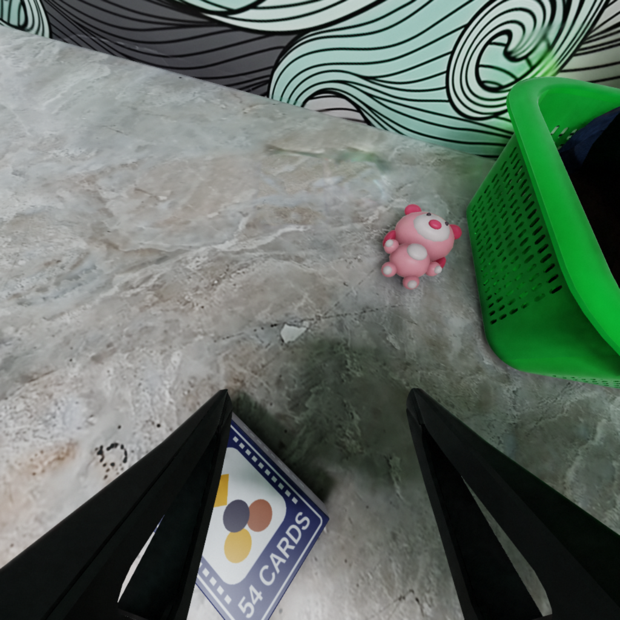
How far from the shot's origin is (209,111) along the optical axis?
10.95 inches

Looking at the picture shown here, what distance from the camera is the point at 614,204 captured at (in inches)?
6.48

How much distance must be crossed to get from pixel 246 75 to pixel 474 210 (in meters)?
0.353

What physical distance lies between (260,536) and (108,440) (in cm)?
11.2

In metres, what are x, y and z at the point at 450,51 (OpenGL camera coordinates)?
(0.158, 0.290, -0.249)

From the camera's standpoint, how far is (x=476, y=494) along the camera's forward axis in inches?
2.28

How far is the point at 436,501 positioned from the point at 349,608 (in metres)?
0.111

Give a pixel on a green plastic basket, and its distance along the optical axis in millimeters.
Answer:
(574, 316), 121 millimeters

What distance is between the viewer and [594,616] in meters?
0.034

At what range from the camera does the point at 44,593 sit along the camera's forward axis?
36mm

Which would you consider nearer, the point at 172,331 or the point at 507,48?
the point at 172,331

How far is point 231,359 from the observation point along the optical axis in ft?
0.550

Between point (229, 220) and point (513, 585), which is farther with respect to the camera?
point (229, 220)

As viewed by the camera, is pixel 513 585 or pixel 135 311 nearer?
pixel 513 585

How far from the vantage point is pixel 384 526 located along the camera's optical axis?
139mm

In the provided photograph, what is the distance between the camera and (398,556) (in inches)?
5.26

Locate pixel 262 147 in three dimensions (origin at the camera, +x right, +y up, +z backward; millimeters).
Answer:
(-56, 192, -261)

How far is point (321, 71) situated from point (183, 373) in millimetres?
394
